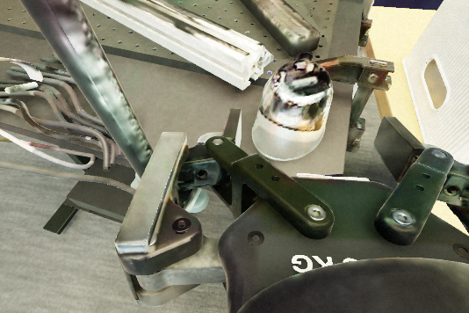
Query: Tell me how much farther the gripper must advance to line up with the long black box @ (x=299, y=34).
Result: 6.8 inches
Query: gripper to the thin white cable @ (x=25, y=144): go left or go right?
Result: Left
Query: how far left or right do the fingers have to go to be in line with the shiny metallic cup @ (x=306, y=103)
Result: 0.2 inches to the right
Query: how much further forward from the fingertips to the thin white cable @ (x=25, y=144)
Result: 0.5 inches
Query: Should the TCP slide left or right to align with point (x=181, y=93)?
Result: Left
